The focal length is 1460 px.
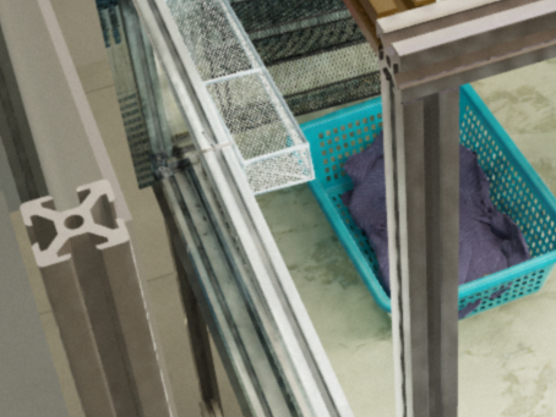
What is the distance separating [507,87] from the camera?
2.071m

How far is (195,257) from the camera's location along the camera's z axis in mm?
1961

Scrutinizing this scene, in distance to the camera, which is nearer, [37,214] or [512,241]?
[37,214]

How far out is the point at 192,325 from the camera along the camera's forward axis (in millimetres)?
2343

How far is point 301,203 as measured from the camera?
76.75 inches

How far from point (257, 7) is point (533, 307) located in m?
0.522

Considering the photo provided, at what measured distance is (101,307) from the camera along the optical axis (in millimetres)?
651

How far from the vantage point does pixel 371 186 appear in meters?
1.909

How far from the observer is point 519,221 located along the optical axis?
6.035ft

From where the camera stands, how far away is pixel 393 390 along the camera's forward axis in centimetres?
172.4

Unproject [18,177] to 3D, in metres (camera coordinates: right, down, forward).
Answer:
(-0.352, -0.042, 1.981)

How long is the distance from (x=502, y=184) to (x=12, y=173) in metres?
0.656

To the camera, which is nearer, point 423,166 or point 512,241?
point 423,166

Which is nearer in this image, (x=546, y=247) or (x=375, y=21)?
(x=375, y=21)

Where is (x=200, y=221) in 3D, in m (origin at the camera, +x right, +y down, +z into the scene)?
(-0.107, 0.019, 2.005)

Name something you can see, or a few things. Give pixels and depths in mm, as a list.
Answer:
- teal plastic basket (516, 158): 1824 mm
- white wire mesh basket (276, 99): 1556 mm

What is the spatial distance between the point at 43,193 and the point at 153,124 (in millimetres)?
180

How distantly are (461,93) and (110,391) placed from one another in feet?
4.264
